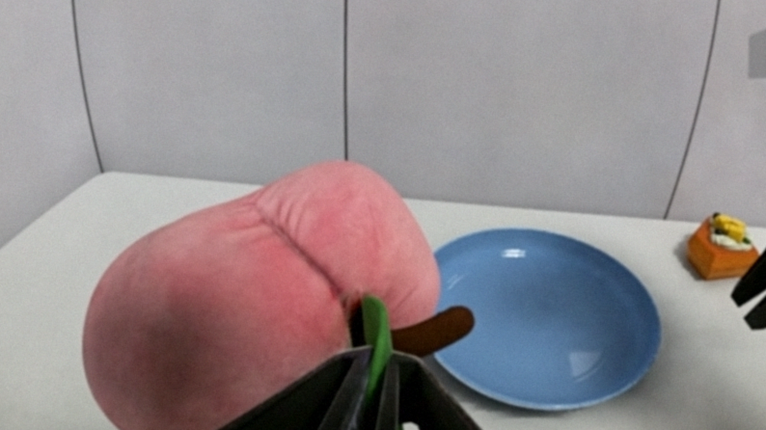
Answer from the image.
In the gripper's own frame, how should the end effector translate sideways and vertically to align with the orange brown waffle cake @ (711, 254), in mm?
309 millimeters right and 20 millimeters down.
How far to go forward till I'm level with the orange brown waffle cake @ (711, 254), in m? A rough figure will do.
About 0.26 meters.
